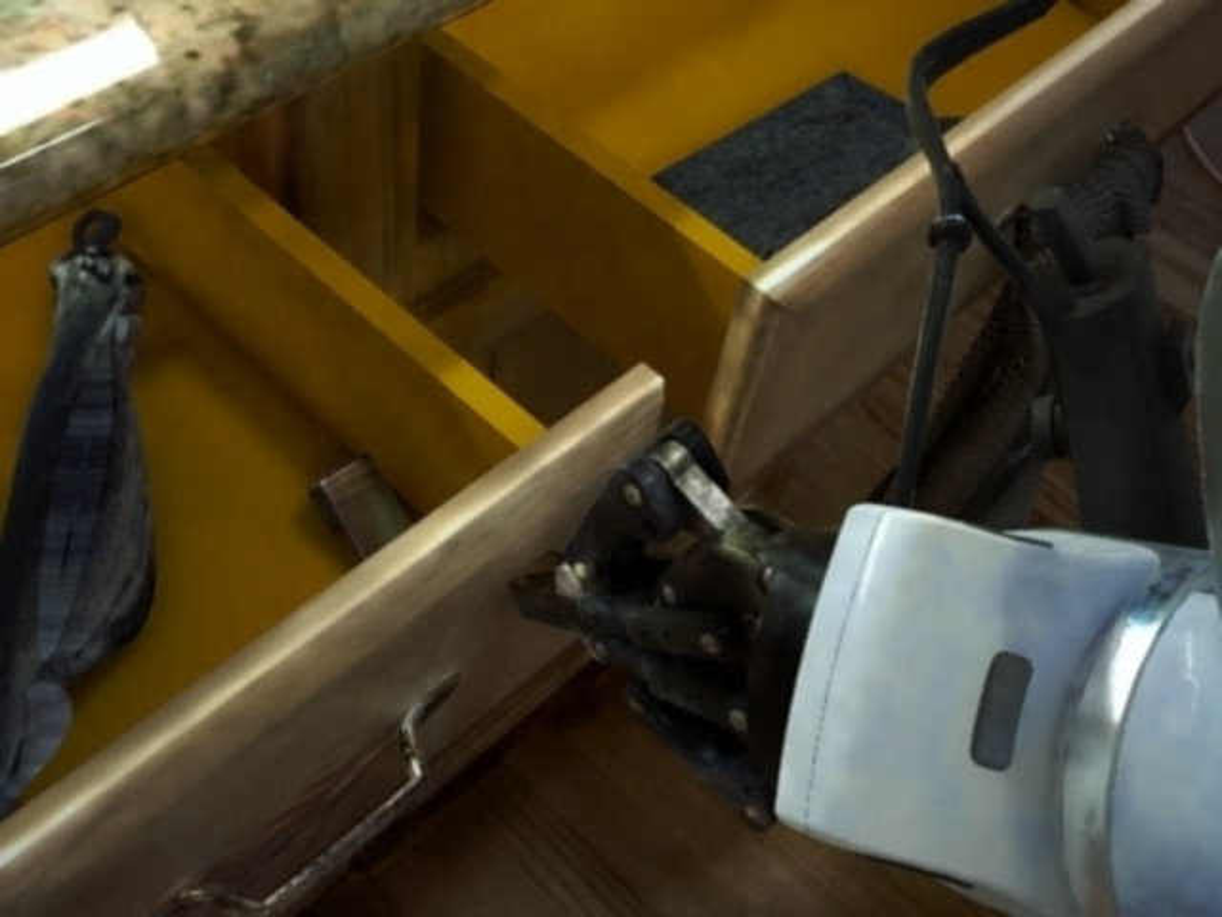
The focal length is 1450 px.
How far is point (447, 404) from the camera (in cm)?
50.5
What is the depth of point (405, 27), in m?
0.511
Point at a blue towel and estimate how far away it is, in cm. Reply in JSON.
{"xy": [65, 556], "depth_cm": 47.3}
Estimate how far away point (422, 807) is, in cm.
127.8
